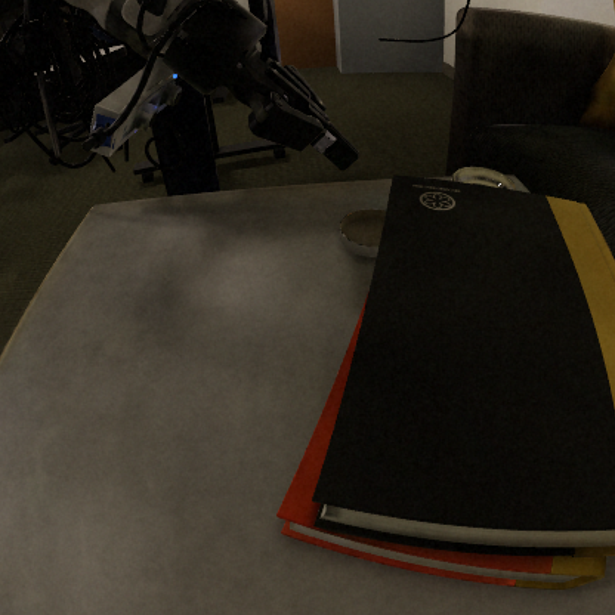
3D dist the red book at x=408, y=559 to the black book at x=454, y=343:
0.111 metres.
deeper object, the black book at x=454, y=343 vs point x=124, y=399:
Point x=124, y=399.
distance camera to point x=414, y=160:
1.479 metres.
3D dist point x=503, y=228 to point x=228, y=129:
1.859 metres.
